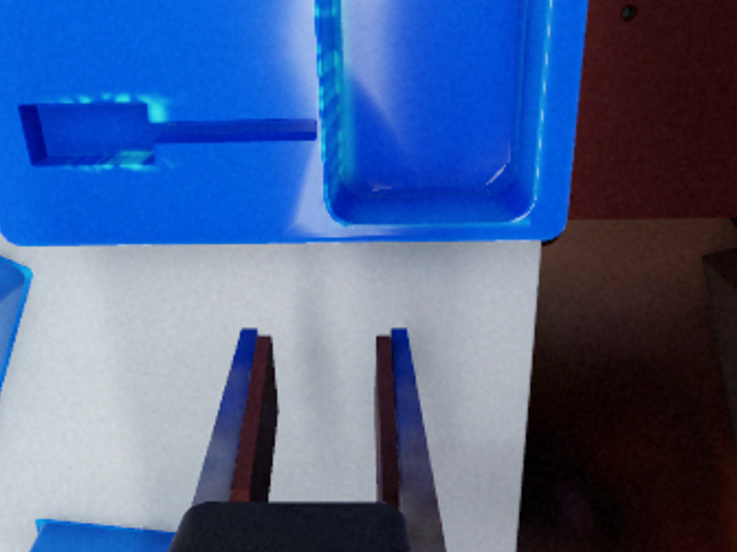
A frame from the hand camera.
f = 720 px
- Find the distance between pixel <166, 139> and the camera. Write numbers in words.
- One hundred seventy-three millimetres
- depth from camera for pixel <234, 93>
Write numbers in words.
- One hundred sixty-five millimetres
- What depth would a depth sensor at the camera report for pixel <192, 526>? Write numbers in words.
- Sixty-nine millimetres
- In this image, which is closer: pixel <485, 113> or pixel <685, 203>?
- Pixel <485, 113>
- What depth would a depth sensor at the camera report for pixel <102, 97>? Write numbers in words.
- One hundred sixty-seven millimetres
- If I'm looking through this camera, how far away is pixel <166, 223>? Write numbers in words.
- One hundred seventy-eight millimetres
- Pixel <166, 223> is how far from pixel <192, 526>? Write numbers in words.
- One hundred twenty millimetres
